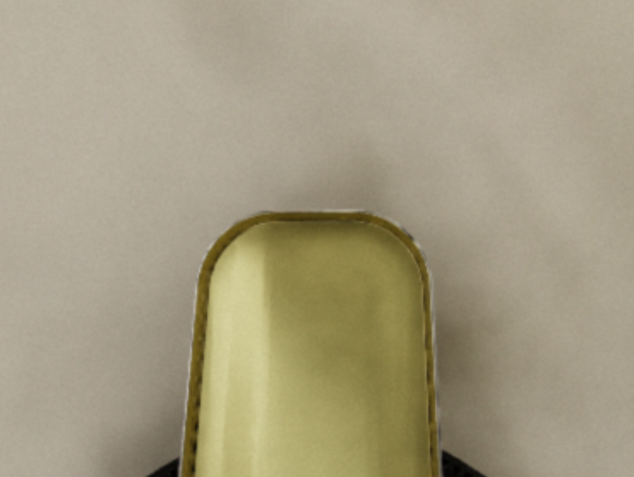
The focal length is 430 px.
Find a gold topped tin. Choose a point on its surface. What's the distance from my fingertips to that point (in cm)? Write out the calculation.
Where the fingertips would meet: pixel (316, 475), depth ≈ 13.0 cm
Gold topped tin: pixel (309, 338), depth ≈ 10.1 cm
Forward = object depth − fingertip depth = 10.1 − 13.0 = -2.9 cm
Right of the fingertips ≈ -0.1 cm
Down from the fingertips ≈ -4.7 cm
Total distance = √(forward² + right² + down²) = √((-2.9)² + (-0.1)² + (-4.7)²) = 5.5 cm
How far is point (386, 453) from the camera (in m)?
0.10
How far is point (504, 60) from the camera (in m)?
0.22
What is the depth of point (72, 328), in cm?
14.7
